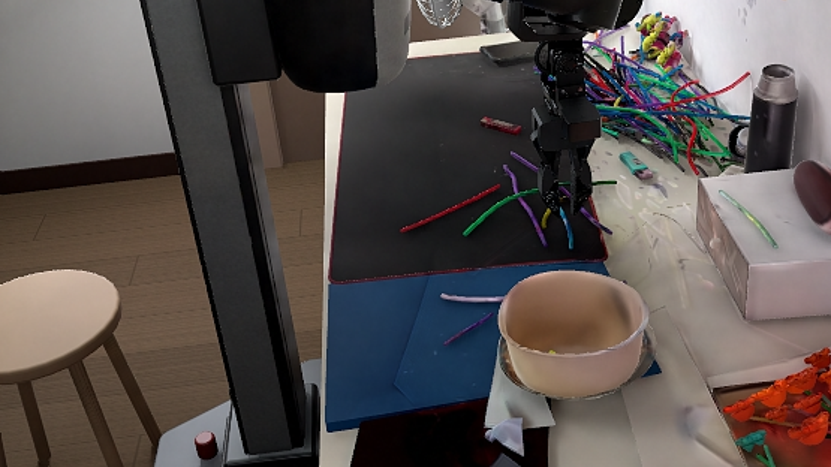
Estimate how far from the lens the beige basin @ (595, 339) is. I need it in meters. 1.29
Does a 0.2 meters opening suffice to grasp the beige basin @ (595, 339) across its width? (yes/no) yes
What's the depth to the black thermos flask @ (767, 141) (meters)? 1.51
how far away is the maroon glasses case @ (824, 202) from the blue mat @ (406, 325)
I need it in meters. 0.56
